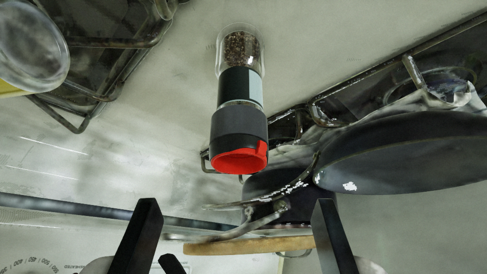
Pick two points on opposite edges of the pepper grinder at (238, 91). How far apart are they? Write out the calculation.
Actual span: about 12.2 cm
Opposite edges: (238, 22), (238, 174)
Span in pixels = 174 - 22 = 152 px
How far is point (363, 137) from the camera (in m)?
0.224
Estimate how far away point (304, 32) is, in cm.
20.2
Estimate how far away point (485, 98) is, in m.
0.319
